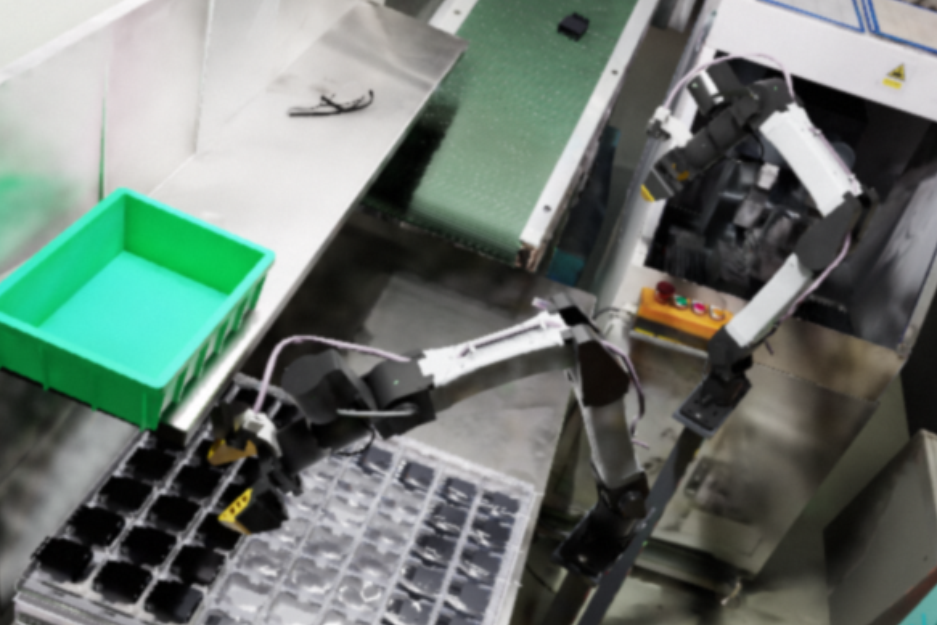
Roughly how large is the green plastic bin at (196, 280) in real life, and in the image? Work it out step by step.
Actual size ≈ 18.9 cm
Edge pixels: (25, 262), (221, 347)
Size in pixels = √((221 − 25)² + (347 − 262)²) = 214 px
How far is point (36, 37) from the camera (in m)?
0.874
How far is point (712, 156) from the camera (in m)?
1.640
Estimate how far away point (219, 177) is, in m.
1.182
